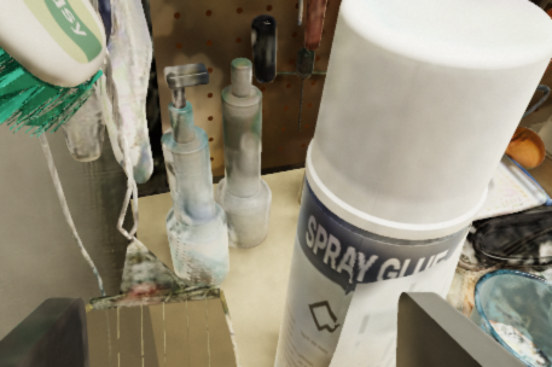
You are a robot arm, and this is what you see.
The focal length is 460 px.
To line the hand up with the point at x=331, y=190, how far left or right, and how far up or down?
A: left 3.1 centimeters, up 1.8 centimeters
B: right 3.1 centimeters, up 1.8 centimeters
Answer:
B
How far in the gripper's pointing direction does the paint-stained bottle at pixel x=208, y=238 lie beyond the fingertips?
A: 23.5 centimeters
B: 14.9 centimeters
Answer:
A
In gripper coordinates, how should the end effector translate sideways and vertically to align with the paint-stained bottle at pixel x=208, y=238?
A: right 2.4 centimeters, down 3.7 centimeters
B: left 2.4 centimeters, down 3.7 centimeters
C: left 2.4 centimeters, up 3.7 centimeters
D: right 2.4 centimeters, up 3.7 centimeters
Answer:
B
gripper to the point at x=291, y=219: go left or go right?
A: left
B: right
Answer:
B
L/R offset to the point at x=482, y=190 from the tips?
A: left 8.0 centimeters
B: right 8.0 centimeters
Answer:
B
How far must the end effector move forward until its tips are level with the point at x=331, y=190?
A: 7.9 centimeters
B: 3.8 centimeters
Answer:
A
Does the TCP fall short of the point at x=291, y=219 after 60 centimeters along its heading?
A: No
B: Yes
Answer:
A
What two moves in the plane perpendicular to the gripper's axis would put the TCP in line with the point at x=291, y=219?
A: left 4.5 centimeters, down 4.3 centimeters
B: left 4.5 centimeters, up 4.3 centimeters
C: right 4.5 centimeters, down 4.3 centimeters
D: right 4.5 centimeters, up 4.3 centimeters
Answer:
C
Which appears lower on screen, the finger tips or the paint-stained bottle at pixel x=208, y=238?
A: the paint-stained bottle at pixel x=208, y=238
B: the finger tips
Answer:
B
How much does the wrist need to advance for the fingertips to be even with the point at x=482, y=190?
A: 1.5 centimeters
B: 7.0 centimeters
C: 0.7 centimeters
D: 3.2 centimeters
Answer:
B
